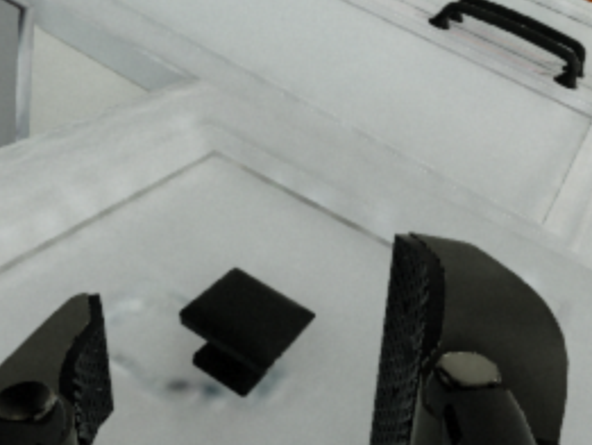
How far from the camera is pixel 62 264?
0.18 m

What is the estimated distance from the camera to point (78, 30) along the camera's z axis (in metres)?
0.34

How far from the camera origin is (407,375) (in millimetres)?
109

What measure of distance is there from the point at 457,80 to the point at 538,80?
8.0 cm

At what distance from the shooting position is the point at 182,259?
0.20 m

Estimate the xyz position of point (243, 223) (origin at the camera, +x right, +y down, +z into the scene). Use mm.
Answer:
(-19, 1, 227)

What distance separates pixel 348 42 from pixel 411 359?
0.37m

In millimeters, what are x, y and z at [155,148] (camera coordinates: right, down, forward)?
(-56, -28, 246)

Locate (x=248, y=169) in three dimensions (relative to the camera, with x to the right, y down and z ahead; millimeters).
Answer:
(-20, -21, 256)

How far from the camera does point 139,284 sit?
18.6 cm

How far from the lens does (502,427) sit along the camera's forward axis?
0.07 m

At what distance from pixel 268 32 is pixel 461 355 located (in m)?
0.36

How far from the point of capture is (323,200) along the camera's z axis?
24.9cm

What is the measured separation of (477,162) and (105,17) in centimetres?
21.7

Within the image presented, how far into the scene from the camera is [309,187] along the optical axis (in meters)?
0.25

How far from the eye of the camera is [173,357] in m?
0.17
